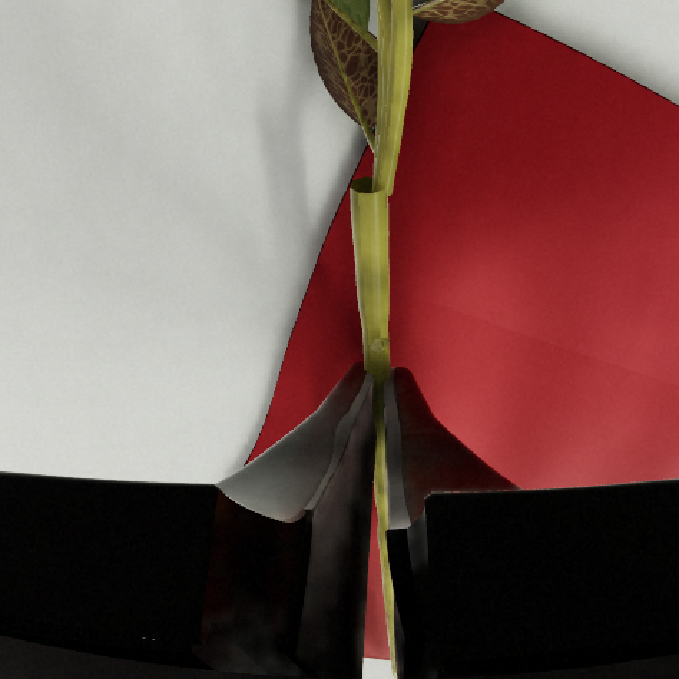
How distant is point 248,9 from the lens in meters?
0.109

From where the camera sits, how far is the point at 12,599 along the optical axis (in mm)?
33

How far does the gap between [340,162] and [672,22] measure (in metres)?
0.074

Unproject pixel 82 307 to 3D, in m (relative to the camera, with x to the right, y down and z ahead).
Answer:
(-0.068, -0.008, 0.160)

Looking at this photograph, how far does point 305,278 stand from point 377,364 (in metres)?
0.029

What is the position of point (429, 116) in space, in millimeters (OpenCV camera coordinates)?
(17, -43, 117)

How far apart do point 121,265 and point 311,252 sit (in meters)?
0.048

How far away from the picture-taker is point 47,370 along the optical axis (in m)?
0.177

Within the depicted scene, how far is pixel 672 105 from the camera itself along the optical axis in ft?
0.351

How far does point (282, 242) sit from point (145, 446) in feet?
0.299

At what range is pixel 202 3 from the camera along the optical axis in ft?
0.356

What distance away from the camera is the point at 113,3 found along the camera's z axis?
109 millimetres

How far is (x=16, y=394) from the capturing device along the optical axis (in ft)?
0.610

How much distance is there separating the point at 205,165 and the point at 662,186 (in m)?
0.098

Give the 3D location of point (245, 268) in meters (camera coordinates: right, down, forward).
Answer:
(-0.022, -0.017, 0.148)

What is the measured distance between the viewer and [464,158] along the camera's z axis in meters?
0.122

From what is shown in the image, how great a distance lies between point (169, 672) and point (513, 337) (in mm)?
133

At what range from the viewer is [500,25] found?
0.338 ft
